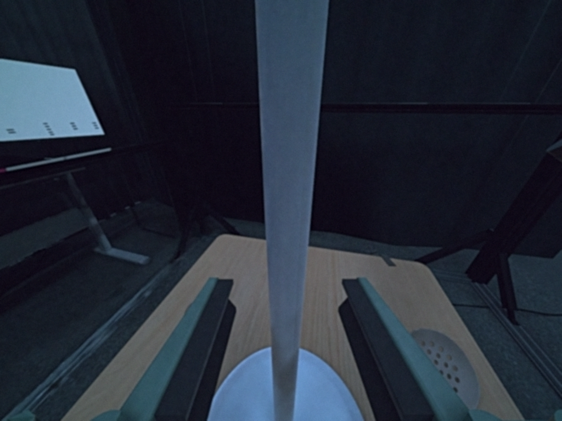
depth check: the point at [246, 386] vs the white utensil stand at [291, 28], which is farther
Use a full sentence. Seen from the camera, of the point at [246, 386] and the white utensil stand at [291, 28] the further one is the point at [246, 386].
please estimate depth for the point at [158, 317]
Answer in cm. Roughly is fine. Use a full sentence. Relative to the camera, the point at [158, 317] sits at a depth of 36 centimeters.
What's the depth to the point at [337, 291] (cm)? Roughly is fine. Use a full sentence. The camera is separated from the point at [337, 291] by 42 centimeters.
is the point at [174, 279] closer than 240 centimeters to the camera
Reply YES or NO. YES
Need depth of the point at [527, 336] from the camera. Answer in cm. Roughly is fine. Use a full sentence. Looking through the camera, the point at [527, 336] is about 88 centimeters away.
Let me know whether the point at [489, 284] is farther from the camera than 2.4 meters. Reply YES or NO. NO
